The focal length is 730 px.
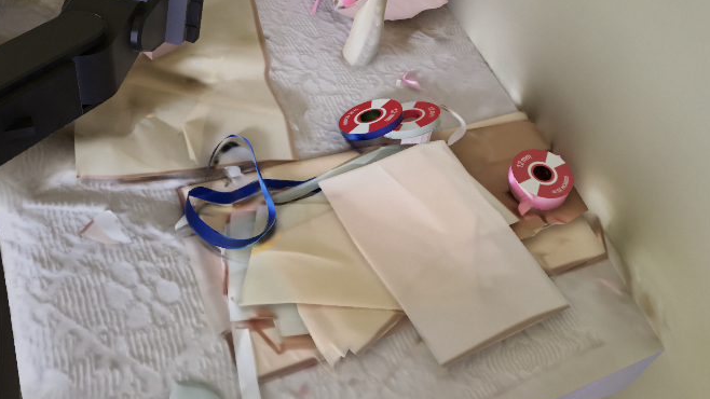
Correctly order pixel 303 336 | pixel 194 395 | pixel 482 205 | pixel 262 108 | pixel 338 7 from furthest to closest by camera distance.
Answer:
pixel 338 7, pixel 262 108, pixel 482 205, pixel 303 336, pixel 194 395

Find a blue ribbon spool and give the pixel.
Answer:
(385, 112)

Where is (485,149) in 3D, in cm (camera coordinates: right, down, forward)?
(19.2, -7.4, 106.2)

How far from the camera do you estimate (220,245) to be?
888 mm

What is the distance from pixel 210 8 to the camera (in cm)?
119.6

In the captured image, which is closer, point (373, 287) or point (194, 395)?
point (194, 395)

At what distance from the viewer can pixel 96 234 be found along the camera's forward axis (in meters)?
0.885

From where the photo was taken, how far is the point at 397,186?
967mm

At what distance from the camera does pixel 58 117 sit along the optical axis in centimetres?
64.2

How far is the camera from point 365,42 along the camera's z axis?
1.144m

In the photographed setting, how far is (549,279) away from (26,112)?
0.622 meters

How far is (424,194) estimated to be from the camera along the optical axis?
3.168 feet

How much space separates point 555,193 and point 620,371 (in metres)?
0.247

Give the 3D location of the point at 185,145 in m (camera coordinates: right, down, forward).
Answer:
(-0.227, -0.074, 0.995)

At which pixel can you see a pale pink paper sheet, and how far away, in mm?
(417,245), 918 mm

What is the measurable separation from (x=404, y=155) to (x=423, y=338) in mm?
267

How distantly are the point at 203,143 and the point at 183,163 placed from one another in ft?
0.146

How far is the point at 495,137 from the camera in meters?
1.081

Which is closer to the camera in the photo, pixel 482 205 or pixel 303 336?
pixel 303 336

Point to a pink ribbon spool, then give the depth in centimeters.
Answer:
(554, 195), 98.5 centimeters
